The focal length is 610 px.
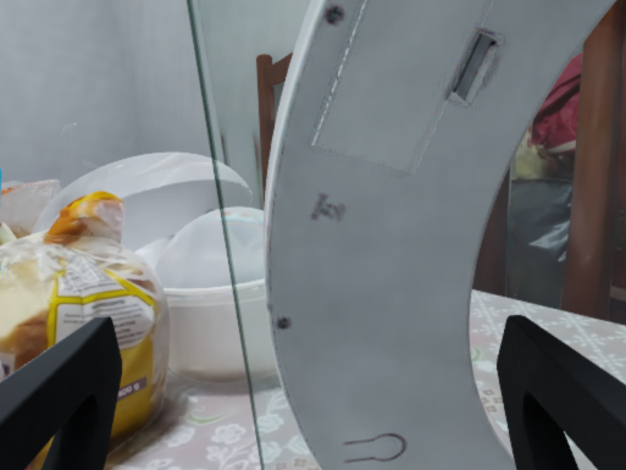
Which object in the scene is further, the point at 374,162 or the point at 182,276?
the point at 182,276

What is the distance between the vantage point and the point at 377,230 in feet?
0.445

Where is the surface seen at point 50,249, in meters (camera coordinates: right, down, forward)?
(-0.165, 0.009, 0.382)

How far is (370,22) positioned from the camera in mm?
112

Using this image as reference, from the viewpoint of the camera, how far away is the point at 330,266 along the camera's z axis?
5.50 inches

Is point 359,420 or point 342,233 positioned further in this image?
point 359,420

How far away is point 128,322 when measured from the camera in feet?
1.224

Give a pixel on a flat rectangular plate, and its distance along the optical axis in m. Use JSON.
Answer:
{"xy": [382, 92], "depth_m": 0.119}

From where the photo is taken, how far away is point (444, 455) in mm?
178

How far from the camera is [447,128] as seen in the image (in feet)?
0.409

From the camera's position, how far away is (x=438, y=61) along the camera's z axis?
11.7 cm

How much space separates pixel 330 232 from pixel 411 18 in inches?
1.88

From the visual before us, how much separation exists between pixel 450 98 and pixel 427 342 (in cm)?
6.4

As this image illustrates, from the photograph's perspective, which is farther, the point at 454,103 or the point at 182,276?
the point at 182,276

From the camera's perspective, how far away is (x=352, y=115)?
12.1 cm

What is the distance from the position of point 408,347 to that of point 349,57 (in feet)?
0.249

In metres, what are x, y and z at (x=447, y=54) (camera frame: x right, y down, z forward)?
(0.026, -0.035, 0.116)
